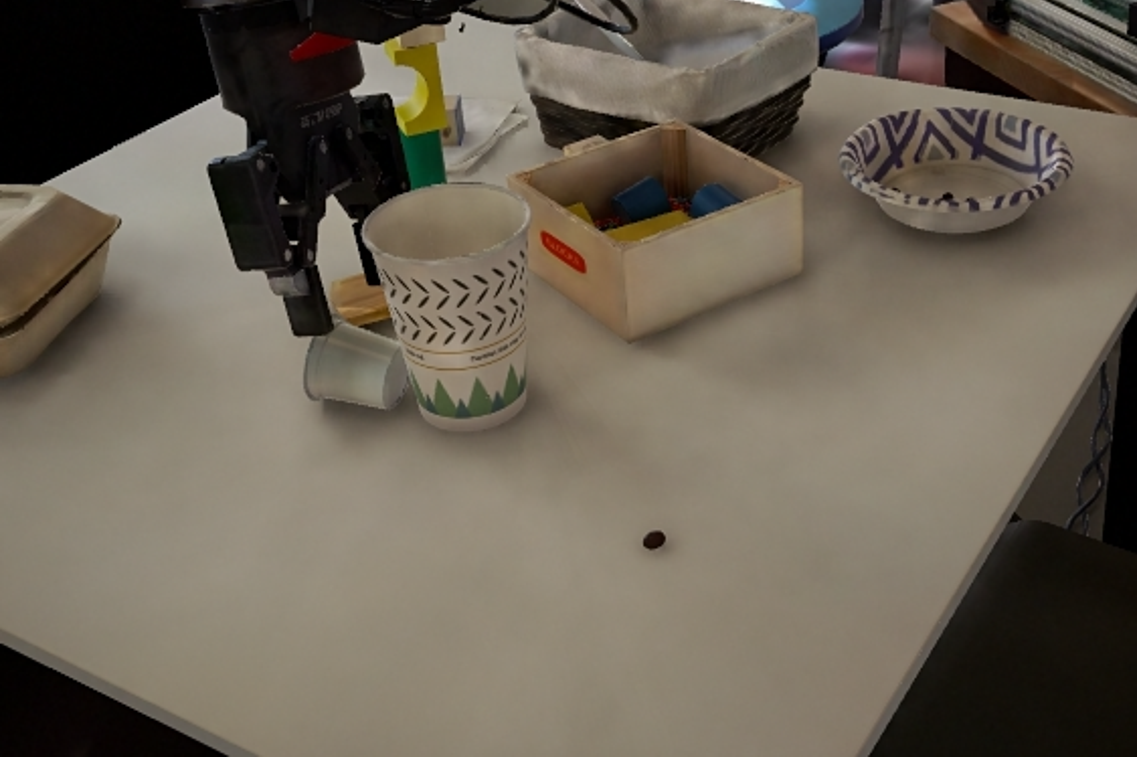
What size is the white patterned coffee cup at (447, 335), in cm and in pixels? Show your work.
True span ≈ 13.2 cm
Edges: (447, 184), (447, 428)
Span in pixels = 428 - 184 = 244 px
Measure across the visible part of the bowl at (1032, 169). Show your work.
True span ≈ 14.5 cm
Edges: (841, 170), (1071, 170)
Span in pixels = 1071 - 841 = 230 px
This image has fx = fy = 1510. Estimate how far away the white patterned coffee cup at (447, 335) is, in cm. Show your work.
Distance = focal length × true span / span in pixels = 1510 × 13.2 / 244 = 81.7 cm
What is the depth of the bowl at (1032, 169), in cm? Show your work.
Distance = focal length × true span / span in pixels = 1510 × 14.5 / 230 = 95.2 cm
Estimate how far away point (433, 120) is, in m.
1.015
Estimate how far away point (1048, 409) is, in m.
0.800
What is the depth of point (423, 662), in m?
0.666
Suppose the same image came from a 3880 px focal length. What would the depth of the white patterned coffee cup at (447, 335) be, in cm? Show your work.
Distance = focal length × true span / span in pixels = 3880 × 13.2 / 244 = 209.9 cm
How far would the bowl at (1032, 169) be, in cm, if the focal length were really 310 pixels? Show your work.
Distance = focal length × true span / span in pixels = 310 × 14.5 / 230 = 19.5 cm
